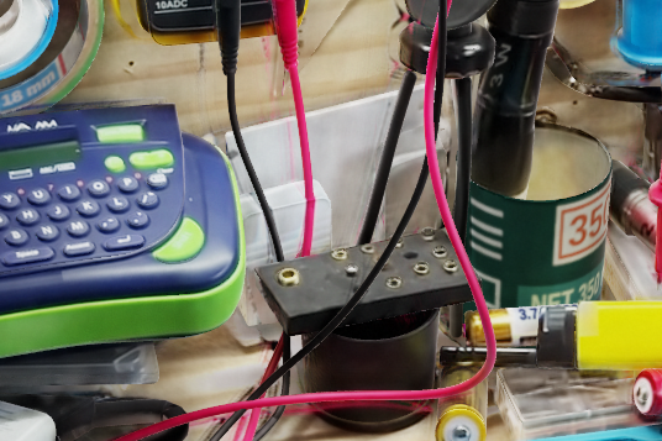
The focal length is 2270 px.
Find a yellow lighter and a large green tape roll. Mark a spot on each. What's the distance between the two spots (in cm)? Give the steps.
Yellow lighter: pixel (609, 344), depth: about 82.9 cm
Large green tape roll: pixel (87, 35), depth: about 83.4 cm
Gap across the image: about 22.2 cm
Depth gap = 83.4 - 82.9 = 0.5 cm
Straight-line distance = sqrt(gap across the image^2 + depth gap^2) = sqrt(22.2^2 + 0.5^2) = 22.2 cm
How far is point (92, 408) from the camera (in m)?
0.829
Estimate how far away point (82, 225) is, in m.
0.799
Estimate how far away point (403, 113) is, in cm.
85.5
